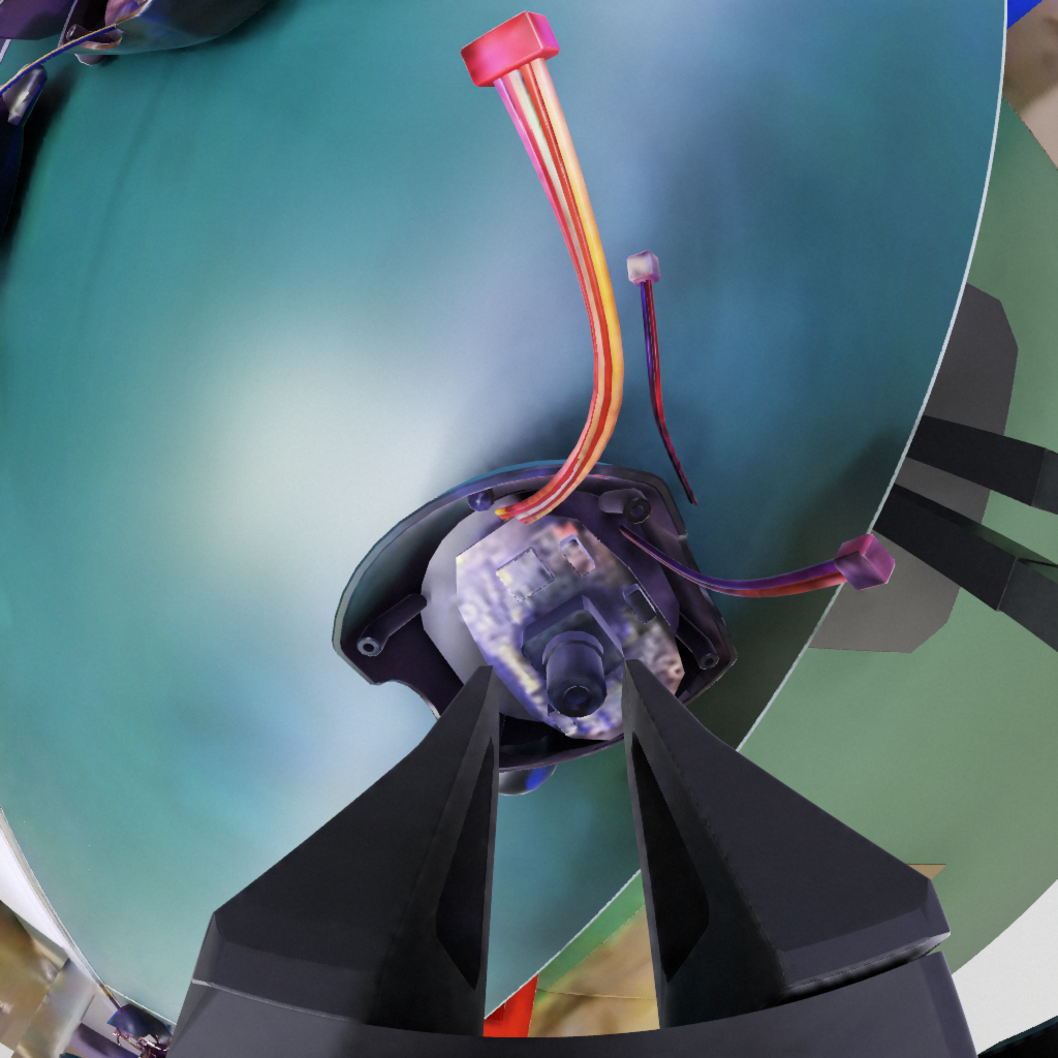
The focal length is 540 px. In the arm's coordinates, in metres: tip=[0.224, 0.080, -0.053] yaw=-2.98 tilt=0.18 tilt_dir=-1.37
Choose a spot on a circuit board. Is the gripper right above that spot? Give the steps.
Circuit board: at (597, 610)
Going straight down, the gripper lands at: (558, 663)
Gap right in the image ≈ 0.010 m
Gap up in the image ≈ 0.009 m
Image right, in the arm's axes = (cos(yaw), sin(yaw)) = (cos(-2.98), sin(-2.98)) = (-0.987, -0.161)
Image up, in the arm's axes = (-sin(yaw), cos(yaw)) = (0.161, -0.987)
Move = gap right × image right + gap up × image up = 0.010 × (-0.987, -0.161) + 0.009 × (0.161, -0.987) = (-0.008, -0.010) m
New position = tip + move = (0.224, 0.080) + (-0.008, -0.010) = (0.216, 0.070) m
Distance to move = √((-0.008)² + (-0.010)²) = 0.013 m
Lined up (within 0.02 m)? 0.013 < 0.02, so yes
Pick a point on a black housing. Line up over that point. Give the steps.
Black housing: at (400, 579)
Going straight down, the gripper lands at: (558, 663)
Gap right in the image ≈ -0.038 m
Gap up in the image ≈ 0.014 m
Image right, in the arm's axes = (cos(yaw), sin(yaw)) = (cos(-2.98), sin(-2.98)) = (-0.987, -0.161)
Image up, in the arm's axes = (-sin(yaw), cos(yaw)) = (0.161, -0.987)
Move = gap right × image right + gap up × image up = -0.038 × (-0.987, -0.161) + 0.014 × (0.161, -0.987) = (0.040, -0.008) m
New position = tip + move = (0.224, 0.080) + (0.040, -0.008) = (0.264, 0.072) m
Distance to move = √(0.040² + (-0.008)²) = 0.041 m
Lined up to begin with (within 0.02 m)? 0.041 ≥ 0.02, so no
